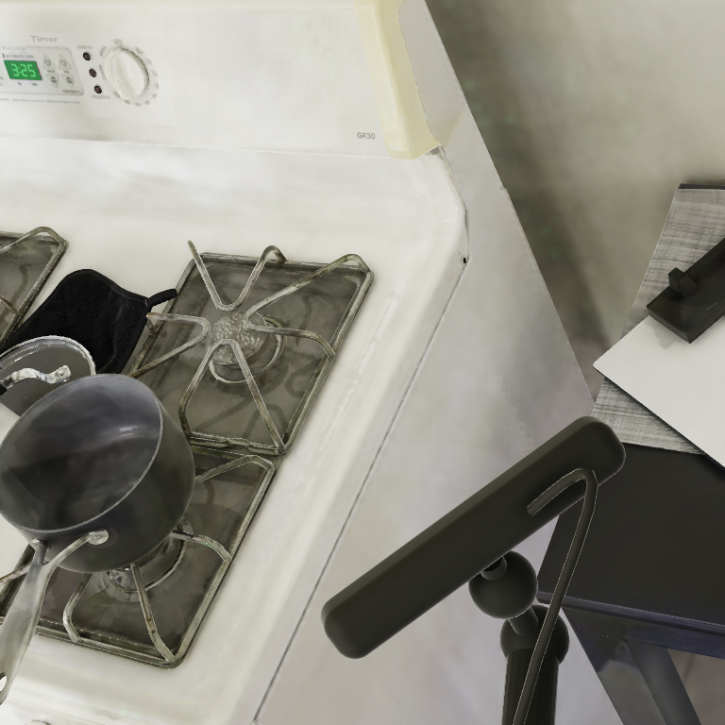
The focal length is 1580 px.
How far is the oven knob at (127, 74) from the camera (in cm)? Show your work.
Actual span ≈ 5.0 cm
Endpoints: (108, 52), (143, 92)
Span in pixels = √((143 − 108)² + (92 − 52)²) = 53 px
Distance = focal length × actual span / span in pixels = 1580 × 5.0 / 53 = 149.1 cm
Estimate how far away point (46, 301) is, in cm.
168.3
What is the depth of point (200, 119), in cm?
151.7
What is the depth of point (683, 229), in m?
1.654
